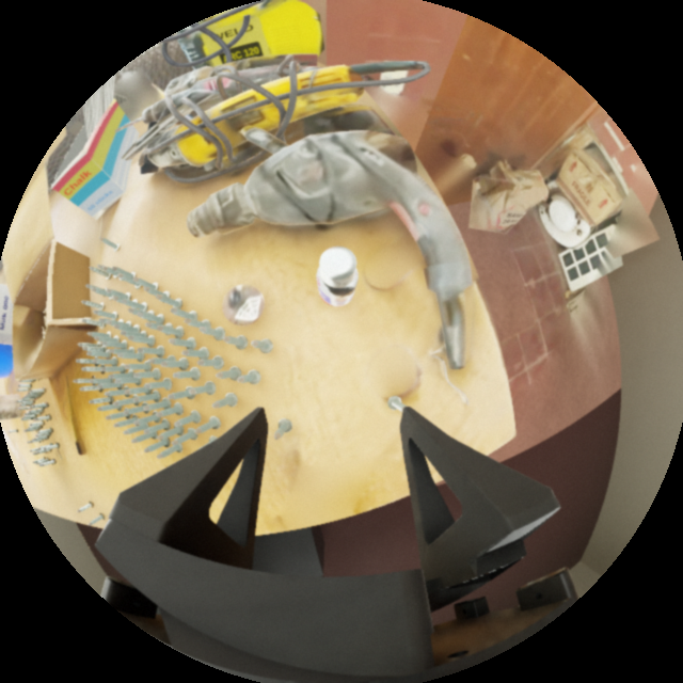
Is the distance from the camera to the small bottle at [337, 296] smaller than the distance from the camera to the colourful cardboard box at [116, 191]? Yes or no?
Yes

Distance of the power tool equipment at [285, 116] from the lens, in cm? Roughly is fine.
I'd say 17 cm.

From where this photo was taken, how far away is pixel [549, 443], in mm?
Estimated at 954 mm.

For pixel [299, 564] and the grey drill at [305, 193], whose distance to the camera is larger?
Pixel [299, 564], by depth.

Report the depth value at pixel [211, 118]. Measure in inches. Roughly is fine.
Approximately 6 in.

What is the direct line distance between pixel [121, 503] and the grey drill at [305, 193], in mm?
Close to 219 mm.

